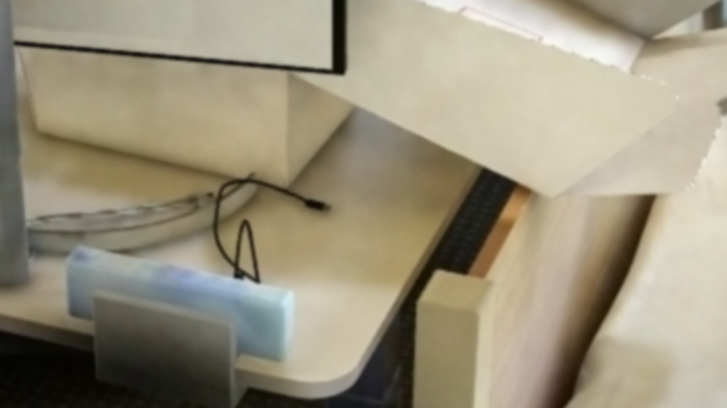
1. What's the as-the-crow-flies distance from the point at (405, 153) to the black cable near (318, 207)?
a) 0.02 m
b) 0.07 m
c) 0.03 m
d) 0.15 m
d
2. What's the z-distance of the black cable near (318, 207) from the camera?
a) 2.21 m
b) 4.17 m
a
3. Quick one: depth of the point at (690, 86)?
a) 4.97 m
b) 2.30 m
b
